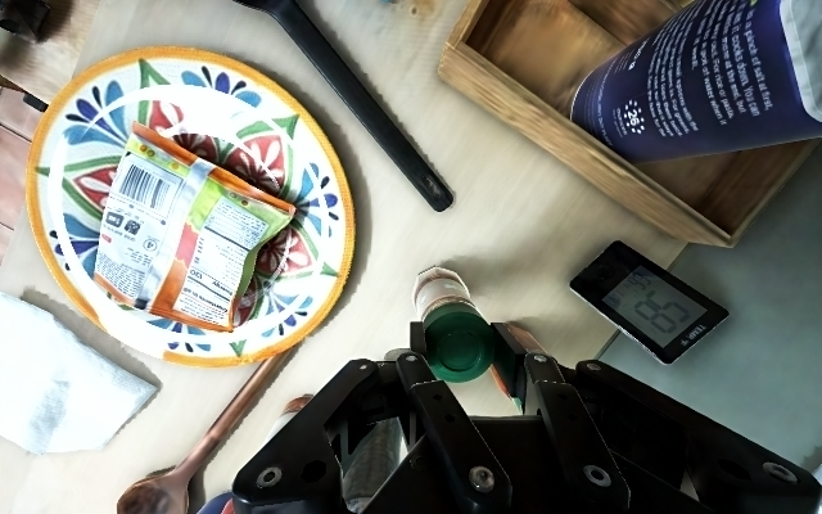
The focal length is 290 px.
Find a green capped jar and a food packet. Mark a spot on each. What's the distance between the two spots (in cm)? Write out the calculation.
Green capped jar: at (432, 287), depth ≈ 20.6 cm
Food packet: at (168, 194), depth ≈ 21.9 cm
Difference across the image ≈ 21.3 cm
Depth difference = 21.9 - 20.6 = 1.3 cm
Straight-line distance = √(difference across the image² + depth difference²) = √(21.3² + 1.3²) = 21.3 cm
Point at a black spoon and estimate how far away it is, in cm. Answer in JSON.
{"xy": [296, 31], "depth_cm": 21.6}
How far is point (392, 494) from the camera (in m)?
0.065
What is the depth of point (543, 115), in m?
0.199
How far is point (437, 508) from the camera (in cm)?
6.2
